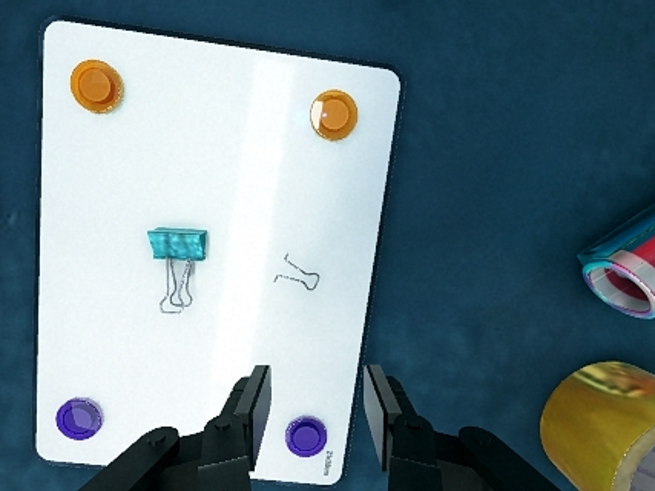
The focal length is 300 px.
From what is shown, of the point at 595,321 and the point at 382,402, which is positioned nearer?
the point at 382,402

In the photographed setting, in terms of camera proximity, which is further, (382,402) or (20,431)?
(20,431)

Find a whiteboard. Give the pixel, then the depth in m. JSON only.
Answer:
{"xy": [181, 126], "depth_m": 0.185}

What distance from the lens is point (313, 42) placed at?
191 millimetres

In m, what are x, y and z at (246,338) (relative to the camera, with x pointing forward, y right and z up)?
(0.204, -0.057, -0.065)

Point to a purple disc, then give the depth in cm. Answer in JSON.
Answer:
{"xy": [307, 441], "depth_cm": 21.0}

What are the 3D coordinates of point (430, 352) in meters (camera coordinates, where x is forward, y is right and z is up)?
(0.221, 0.075, -0.079)

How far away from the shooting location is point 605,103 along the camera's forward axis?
0.209 metres

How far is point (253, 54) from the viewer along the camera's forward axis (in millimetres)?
183

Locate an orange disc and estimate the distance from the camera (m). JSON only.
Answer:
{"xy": [336, 105], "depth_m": 0.184}

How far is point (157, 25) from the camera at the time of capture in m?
0.183

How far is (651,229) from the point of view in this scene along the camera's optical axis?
0.196 m

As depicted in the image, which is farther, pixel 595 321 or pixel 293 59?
pixel 595 321

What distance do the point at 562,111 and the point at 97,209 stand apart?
1.038ft

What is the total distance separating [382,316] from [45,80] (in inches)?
10.49

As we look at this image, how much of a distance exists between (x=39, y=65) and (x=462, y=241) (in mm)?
295

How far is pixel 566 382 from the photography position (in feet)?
0.746

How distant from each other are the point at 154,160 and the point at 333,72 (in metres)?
0.128

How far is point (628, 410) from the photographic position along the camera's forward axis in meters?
0.191

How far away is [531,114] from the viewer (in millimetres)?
206
